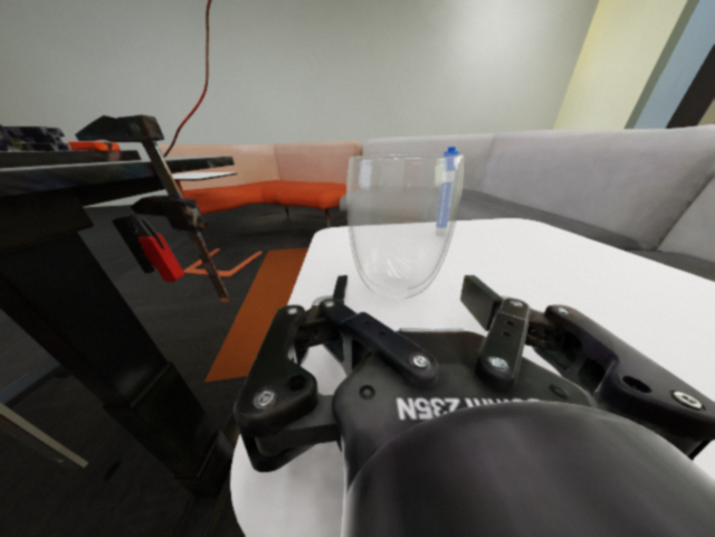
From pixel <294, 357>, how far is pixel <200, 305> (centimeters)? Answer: Around 140.8 cm, point to point.
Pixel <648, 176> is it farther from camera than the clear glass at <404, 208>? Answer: yes
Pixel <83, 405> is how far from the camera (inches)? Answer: Estimated at 28.8 in.
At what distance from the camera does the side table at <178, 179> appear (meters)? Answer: Around 1.189 m.
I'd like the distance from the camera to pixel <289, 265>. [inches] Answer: 62.3 in.
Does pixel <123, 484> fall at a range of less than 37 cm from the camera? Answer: no
